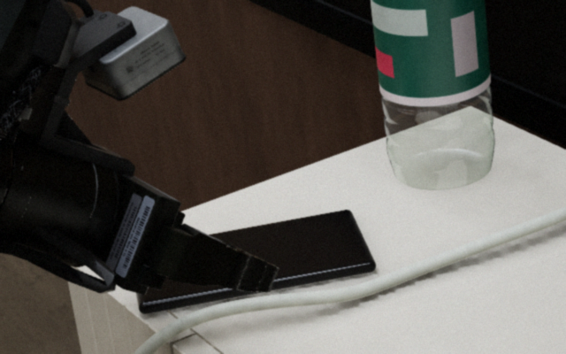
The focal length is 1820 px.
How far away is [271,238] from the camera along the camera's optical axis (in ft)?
3.56

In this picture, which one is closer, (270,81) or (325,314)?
(325,314)

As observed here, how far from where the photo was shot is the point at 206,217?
3.737 feet

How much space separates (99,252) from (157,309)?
0.436 feet

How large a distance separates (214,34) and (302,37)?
17.5 cm

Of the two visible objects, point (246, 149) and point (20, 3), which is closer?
point (20, 3)

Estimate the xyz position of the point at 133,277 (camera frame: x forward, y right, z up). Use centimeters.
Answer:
(88.5, -7.3, -4.9)

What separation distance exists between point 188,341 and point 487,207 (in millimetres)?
217

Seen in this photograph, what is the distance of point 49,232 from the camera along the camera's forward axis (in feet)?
2.88

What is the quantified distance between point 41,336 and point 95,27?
3.463ft

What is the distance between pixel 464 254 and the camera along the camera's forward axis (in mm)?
1036

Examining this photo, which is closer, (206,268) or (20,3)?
(20,3)

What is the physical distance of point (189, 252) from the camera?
887mm

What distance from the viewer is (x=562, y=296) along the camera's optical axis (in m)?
0.99

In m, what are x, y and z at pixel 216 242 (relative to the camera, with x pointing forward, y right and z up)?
(0.895, -0.033, -0.032)

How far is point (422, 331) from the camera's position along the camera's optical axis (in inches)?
38.56

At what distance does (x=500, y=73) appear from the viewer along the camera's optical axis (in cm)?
127.9
